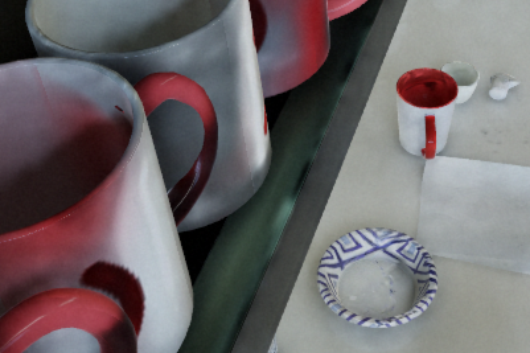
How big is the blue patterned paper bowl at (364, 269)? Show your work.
True size: about 15.2 cm
Edges: (316, 277), (437, 277)
Size in the image = 437 - 316 = 121 px
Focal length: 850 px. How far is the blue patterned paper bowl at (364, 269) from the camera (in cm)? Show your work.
Depth = focal length * true size / size in the image = 850 * 15.2 / 121 = 106.8 cm
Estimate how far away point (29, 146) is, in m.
0.309
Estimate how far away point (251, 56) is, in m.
0.331
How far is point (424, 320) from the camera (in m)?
1.068
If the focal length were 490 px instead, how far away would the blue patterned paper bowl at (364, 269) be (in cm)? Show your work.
Depth = focal length * true size / size in the image = 490 * 15.2 / 121 = 61.6 cm
